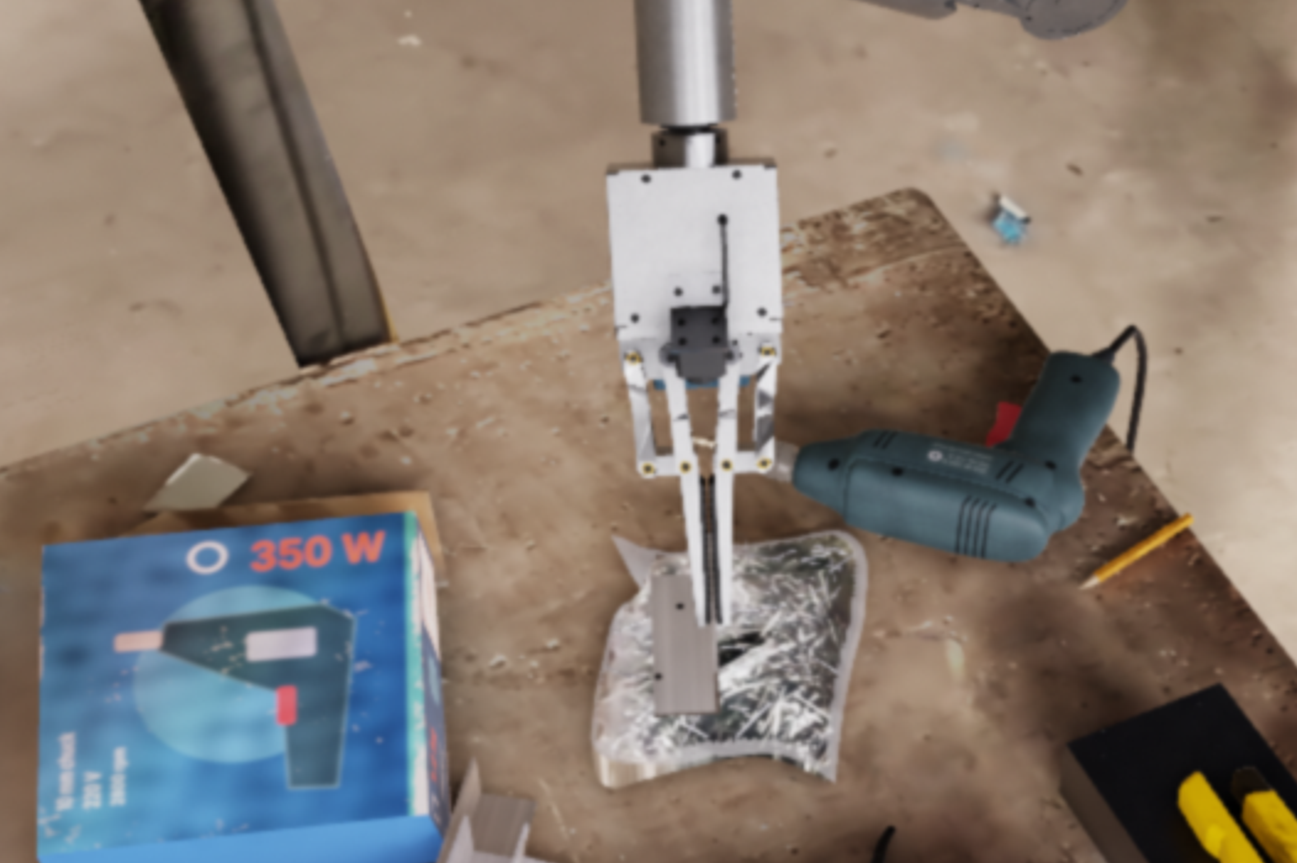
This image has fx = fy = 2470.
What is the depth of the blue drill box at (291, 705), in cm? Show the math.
True size ≈ 20.5 cm
Endpoints: (40, 729), (440, 692)
Size in the image = sqrt((440 - 40)^2 + (729 - 692)^2) = 402 px
Depth = focal length * true size / size in the image = 2470 * 20.5 / 402 = 126.0 cm
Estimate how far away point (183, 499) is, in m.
1.45
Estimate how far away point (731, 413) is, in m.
1.20
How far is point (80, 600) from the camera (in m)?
1.32
